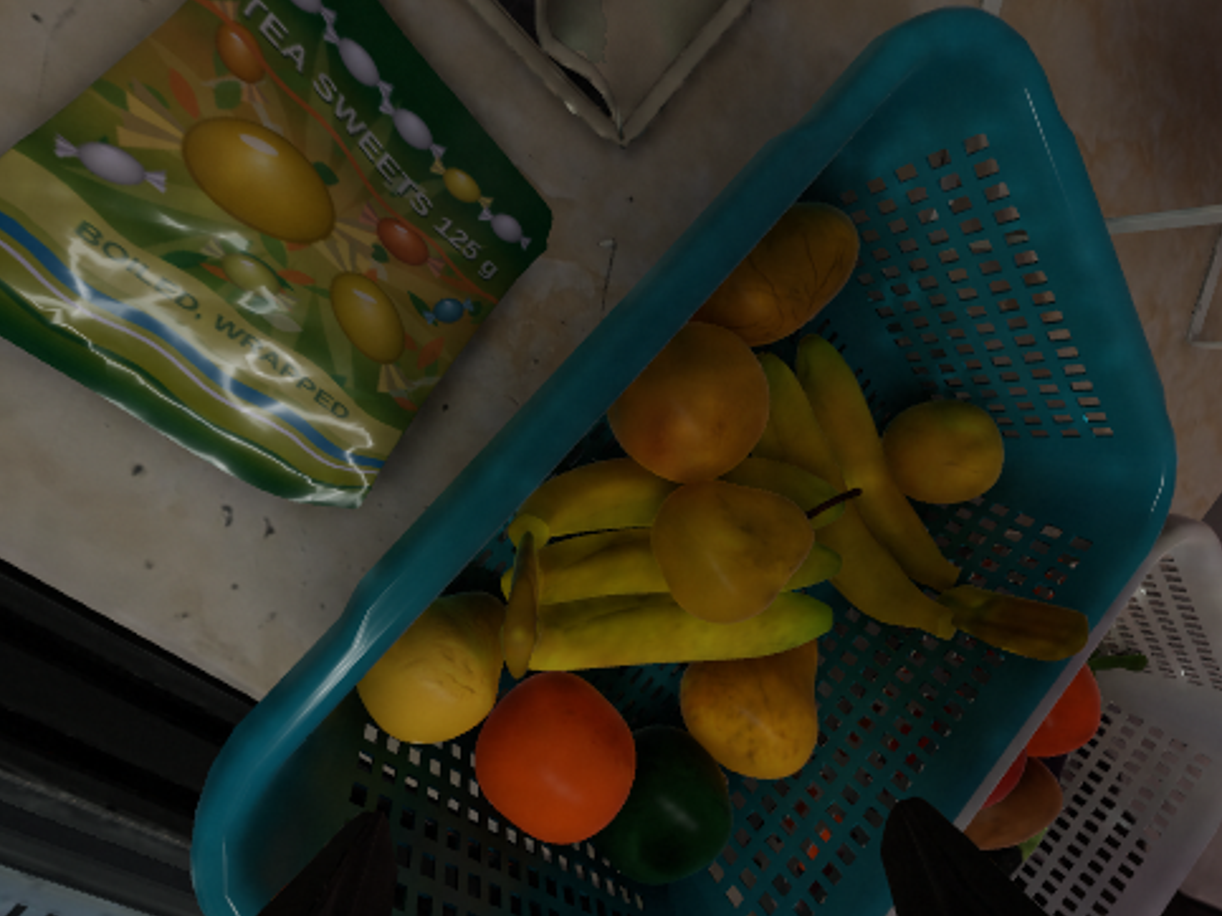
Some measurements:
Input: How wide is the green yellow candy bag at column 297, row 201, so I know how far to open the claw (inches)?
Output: The physical width of the green yellow candy bag at column 297, row 201 comes out to 6.0 in.
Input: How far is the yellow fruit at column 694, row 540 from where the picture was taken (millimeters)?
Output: The z-distance from the camera to the yellow fruit at column 694, row 540 is 213 mm.
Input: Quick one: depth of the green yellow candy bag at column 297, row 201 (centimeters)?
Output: The distance between the lens and the green yellow candy bag at column 297, row 201 is 19.0 cm.
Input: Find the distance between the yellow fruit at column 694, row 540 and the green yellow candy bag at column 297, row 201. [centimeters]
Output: Straight-line distance, the yellow fruit at column 694, row 540 to the green yellow candy bag at column 297, row 201: 17.2 cm.
